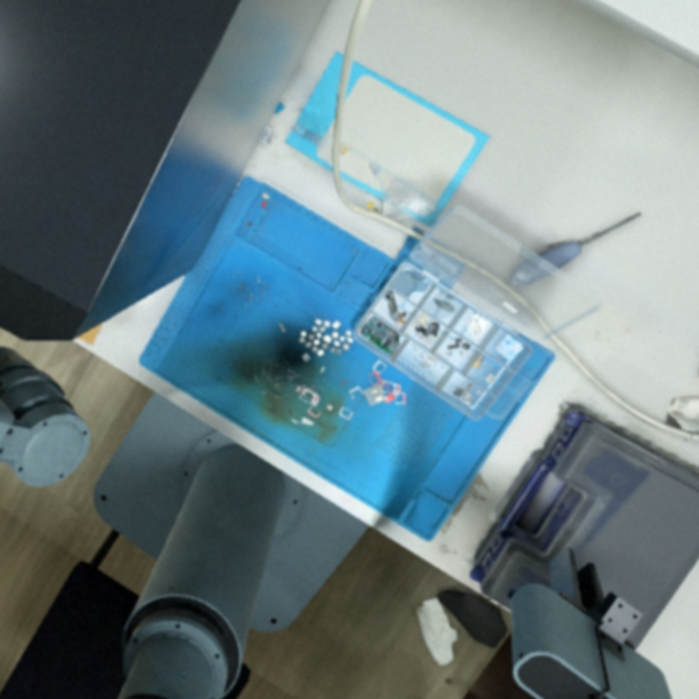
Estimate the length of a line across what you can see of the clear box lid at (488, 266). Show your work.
Real size ≈ 19.1 cm
Edge pixels: (432, 229), (574, 323)
Apparent size = √((574 - 432)² + (323 - 229)²) = 170 px
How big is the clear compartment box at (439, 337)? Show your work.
Real size ≈ 19.3 cm
Edge pixels: (377, 296), (508, 383)
Apparent size = √((508 - 377)² + (383 - 296)²) = 157 px
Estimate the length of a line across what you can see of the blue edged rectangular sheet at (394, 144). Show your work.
Real size ≈ 13.2 cm
Edge pixels: (368, 192), (422, 97)
Apparent size = √((422 - 368)² + (192 - 97)²) = 109 px
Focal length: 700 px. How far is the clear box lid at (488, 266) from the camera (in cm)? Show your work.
Depth = focal length × real size / apparent size = 700 × 19.1 / 170 = 78.6 cm
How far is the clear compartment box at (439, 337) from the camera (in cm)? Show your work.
Depth = focal length × real size / apparent size = 700 × 19.3 / 157 = 86.1 cm
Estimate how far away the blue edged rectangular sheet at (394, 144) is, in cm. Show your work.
Depth = focal length × real size / apparent size = 700 × 13.2 / 109 = 84.8 cm
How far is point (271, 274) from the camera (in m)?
0.907
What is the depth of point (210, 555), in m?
1.007
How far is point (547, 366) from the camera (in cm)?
86.7
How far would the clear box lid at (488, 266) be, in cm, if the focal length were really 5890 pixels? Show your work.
Depth = focal length × real size / apparent size = 5890 × 19.1 / 170 = 661.8 cm
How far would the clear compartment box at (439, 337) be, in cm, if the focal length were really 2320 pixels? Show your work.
Depth = focal length × real size / apparent size = 2320 × 19.3 / 157 = 285.2 cm
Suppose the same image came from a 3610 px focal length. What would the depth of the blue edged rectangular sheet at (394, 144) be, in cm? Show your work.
Depth = focal length × real size / apparent size = 3610 × 13.2 / 109 = 437.2 cm
